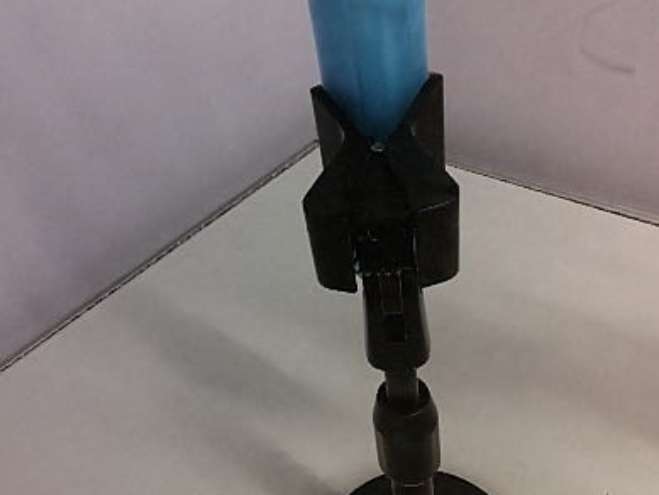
Say the depth of the spot at column 529, row 428. (in inches) Leave out the unit. Answer: 14.8
Checking: how far is the spot at column 385, row 197 from my camera right now (inches)? Leave out the unit. Answer: 6.0
Relative to the camera, is the spot at column 532, row 331 farther off than the spot at column 414, row 307? Answer: yes
The spot at column 532, row 365 — depth (inches)? Leave out the unit. Answer: 16.2
